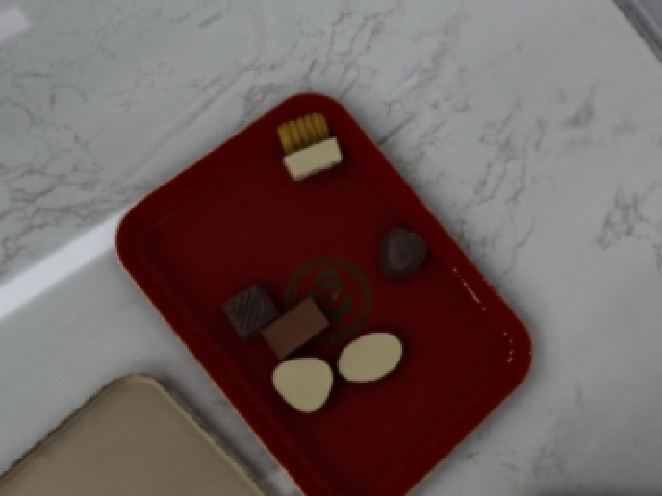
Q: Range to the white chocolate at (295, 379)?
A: 16.2 inches
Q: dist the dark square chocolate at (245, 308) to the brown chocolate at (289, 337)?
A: 1.3 inches
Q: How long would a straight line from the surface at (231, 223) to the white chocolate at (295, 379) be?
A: 4.2 inches
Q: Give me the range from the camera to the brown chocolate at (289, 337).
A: 16.4 inches
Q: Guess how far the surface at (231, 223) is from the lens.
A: 17.3 inches
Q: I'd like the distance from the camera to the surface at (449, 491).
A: 16.7 inches
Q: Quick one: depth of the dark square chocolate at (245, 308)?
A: 16.4 inches
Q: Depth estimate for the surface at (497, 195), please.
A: 17.8 inches
